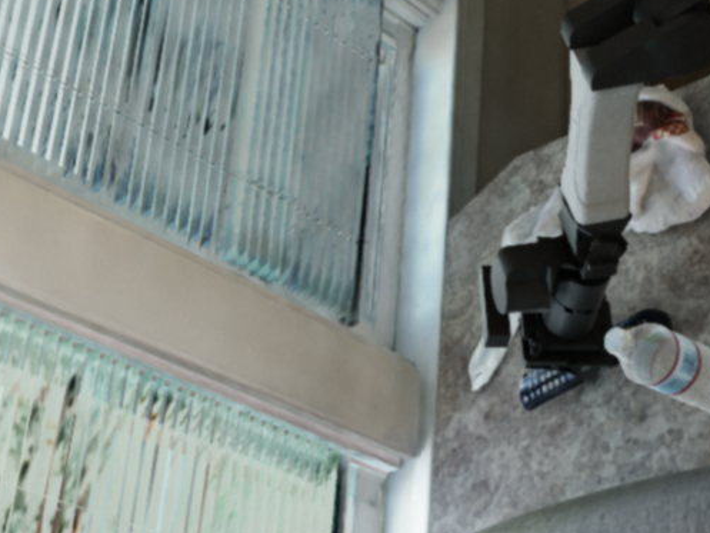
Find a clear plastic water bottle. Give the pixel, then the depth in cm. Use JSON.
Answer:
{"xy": [659, 345], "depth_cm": 147.6}

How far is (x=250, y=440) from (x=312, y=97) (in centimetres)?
50.8

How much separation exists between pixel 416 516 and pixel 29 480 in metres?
0.57

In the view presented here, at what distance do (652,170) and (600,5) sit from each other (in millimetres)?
456

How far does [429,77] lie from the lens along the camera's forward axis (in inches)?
89.42

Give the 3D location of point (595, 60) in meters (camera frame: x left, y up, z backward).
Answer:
(-0.213, 0.183, -1.308)

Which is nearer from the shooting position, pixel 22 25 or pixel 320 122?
pixel 22 25

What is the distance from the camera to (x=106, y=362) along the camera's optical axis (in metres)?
1.70

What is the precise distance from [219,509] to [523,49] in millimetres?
1086

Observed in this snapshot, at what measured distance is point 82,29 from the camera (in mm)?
1780

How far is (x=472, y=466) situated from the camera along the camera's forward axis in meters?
1.82

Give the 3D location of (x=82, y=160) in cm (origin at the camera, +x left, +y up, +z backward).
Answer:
(32.0, 12.4, -173.3)

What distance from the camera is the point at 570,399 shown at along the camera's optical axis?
5.735 feet

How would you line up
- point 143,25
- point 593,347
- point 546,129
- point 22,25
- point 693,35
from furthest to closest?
point 546,129
point 143,25
point 22,25
point 593,347
point 693,35

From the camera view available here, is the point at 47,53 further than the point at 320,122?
No

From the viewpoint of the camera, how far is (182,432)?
1.74 metres

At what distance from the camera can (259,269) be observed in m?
1.89

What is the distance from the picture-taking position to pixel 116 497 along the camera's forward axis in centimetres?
164.5
